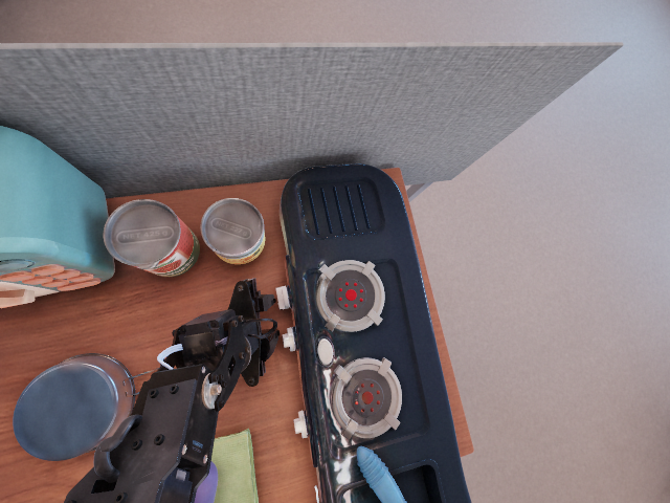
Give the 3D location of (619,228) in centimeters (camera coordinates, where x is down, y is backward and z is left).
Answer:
(-10.9, -145.0, -137.9)

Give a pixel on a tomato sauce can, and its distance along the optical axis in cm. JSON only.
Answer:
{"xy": [188, 256], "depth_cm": 33.1}

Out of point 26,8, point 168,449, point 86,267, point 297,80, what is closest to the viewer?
point 168,449

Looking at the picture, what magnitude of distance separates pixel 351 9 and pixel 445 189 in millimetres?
969

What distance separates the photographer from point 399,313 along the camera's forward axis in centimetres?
35.6

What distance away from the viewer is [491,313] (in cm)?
122.1

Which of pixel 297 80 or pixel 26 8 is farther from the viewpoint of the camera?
pixel 26 8

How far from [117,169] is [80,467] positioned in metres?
0.307

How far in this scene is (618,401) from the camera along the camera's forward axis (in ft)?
4.094

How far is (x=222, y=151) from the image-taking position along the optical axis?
0.328 m

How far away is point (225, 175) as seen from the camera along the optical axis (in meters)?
0.382

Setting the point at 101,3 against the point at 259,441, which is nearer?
the point at 259,441

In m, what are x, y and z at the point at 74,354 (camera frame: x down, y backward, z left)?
(0.110, -0.320, 0.279)

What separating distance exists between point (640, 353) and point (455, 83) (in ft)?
5.623

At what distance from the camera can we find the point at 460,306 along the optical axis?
120.1 cm

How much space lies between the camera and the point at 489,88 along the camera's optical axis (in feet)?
1.038

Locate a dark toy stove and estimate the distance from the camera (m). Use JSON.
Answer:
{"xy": [345, 236], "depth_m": 0.362}

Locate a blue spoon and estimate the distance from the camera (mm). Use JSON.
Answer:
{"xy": [364, 459], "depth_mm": 301}

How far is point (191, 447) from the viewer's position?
0.498 feet

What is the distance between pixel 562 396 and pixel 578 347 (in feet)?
0.724
